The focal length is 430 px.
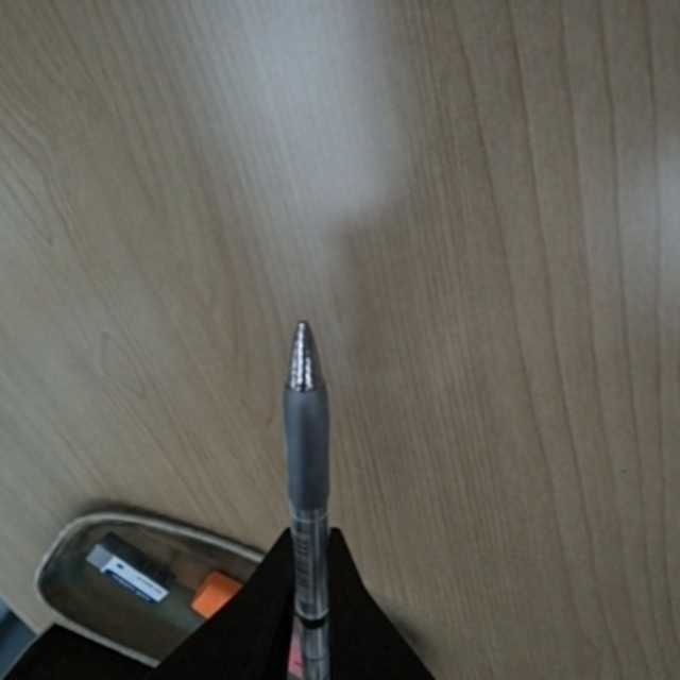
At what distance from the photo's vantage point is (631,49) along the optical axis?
10.1 cm

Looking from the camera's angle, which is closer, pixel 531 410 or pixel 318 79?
pixel 318 79

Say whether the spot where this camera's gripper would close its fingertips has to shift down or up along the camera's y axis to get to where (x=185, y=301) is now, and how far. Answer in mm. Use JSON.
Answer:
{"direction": "up", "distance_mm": 74}

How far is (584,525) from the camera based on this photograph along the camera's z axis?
174 millimetres

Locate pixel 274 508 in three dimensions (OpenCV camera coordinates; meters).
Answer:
(-0.031, 0.080, 0.204)

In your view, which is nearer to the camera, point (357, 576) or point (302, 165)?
point (357, 576)

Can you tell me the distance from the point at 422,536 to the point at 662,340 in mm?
124

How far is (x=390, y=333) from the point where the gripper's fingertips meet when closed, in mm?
71

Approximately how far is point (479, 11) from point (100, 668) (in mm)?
359

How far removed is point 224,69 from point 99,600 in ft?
0.937

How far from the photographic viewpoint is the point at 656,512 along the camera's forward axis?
164 mm

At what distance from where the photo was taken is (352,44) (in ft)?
0.365

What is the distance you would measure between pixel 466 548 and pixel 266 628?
0.137 meters

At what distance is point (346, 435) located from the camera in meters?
0.174

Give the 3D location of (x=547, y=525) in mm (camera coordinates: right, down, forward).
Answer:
(85, 76, 177)

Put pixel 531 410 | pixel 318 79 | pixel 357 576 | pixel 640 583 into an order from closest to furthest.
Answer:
pixel 357 576, pixel 318 79, pixel 531 410, pixel 640 583

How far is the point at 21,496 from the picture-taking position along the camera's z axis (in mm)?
240

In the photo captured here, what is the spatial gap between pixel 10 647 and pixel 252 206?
190.9cm

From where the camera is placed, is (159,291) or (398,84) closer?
(398,84)

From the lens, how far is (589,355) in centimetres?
13.9

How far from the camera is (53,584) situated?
242 mm

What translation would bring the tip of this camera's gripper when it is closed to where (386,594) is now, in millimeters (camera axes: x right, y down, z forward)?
(31, 70, 93)

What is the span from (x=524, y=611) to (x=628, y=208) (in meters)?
0.188

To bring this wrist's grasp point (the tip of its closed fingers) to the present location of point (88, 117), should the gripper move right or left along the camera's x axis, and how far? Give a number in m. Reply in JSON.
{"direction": "left", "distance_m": 0.069}

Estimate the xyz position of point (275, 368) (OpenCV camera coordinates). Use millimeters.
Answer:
(-25, 11, 165)

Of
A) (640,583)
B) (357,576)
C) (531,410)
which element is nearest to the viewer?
(357,576)

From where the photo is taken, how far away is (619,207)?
0.118 meters
